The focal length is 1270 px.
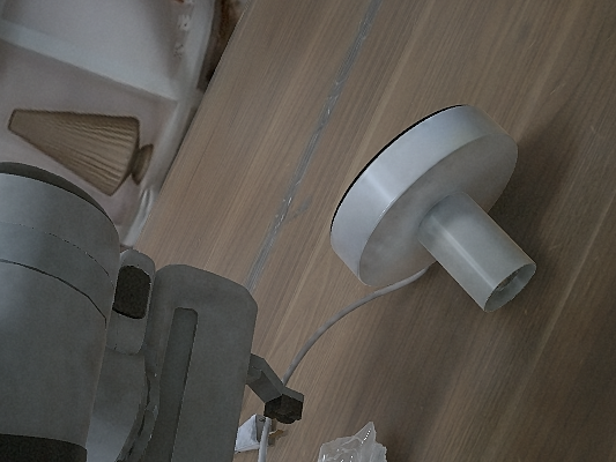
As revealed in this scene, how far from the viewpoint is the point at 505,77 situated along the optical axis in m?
0.831

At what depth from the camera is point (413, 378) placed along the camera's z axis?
78.6cm

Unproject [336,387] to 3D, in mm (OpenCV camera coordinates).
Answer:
(19, 105, 854)

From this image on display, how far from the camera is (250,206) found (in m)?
1.074

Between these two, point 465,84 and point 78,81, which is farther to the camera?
point 78,81

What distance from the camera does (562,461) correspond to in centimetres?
65.2

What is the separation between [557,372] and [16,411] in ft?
1.009

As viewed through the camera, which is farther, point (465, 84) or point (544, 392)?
point (465, 84)

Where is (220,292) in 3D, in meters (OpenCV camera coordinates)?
(-0.050, 0.035, 0.731)

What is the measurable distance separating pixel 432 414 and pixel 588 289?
129mm

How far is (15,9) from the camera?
1198 mm

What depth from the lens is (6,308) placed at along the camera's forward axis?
0.516 metres

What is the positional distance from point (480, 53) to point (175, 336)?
0.307 m

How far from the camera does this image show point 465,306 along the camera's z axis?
77.1cm

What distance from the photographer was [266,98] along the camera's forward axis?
3.716 ft

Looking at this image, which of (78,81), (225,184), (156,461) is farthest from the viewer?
(78,81)

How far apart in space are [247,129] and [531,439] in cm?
53.3
